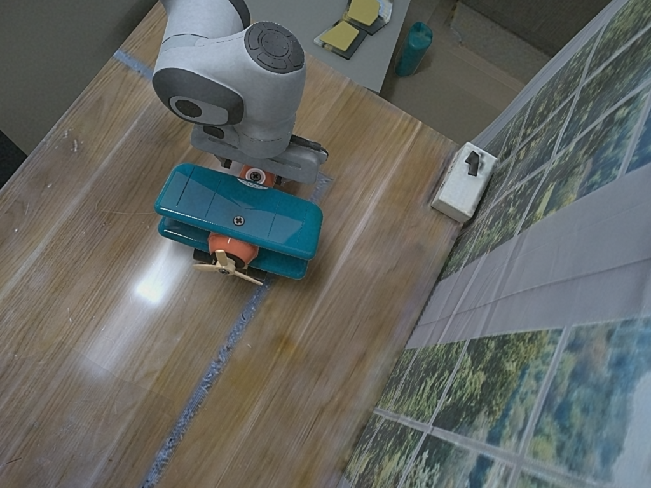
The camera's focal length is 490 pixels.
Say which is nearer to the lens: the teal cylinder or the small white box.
The small white box.
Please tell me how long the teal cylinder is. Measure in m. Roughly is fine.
0.2 m.
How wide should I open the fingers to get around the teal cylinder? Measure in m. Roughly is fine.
0.1 m.
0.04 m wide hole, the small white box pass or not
No.
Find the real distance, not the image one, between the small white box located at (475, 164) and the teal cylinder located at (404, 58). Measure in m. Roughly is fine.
1.1 m.
